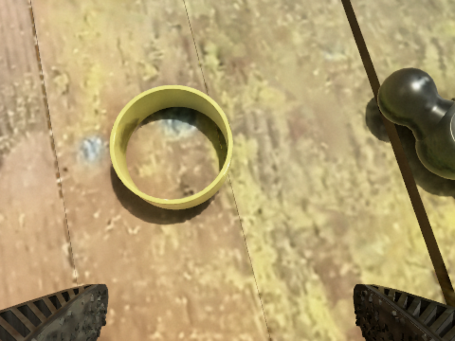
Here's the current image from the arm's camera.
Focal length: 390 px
Q1. lateral/vertical alignment correction for the ball peen hammer
Answer in a sentence.
A1. That's 8.8 cm to the right and 3.5 cm up.

Q2. How much does the wrist need to advance for the fingertips to be even with the yellow ring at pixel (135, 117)? Tell me briefly.
A2. Still 7.3 cm.

Q3. Should you shift left or right to be lined up with the yellow ring? Tell me briefly.
A3. Easy: left.

Q4. How far must the arm move sideways so the gripper is aligned with the spot at pixel (408, 122)? Answer in a sentence.
A4. That's 7.8 cm to the right.

Q5. In the approach direction, what's the distance between the fingertips and the ball peen hammer? Tell me briefly.
A5. 5.2 cm.

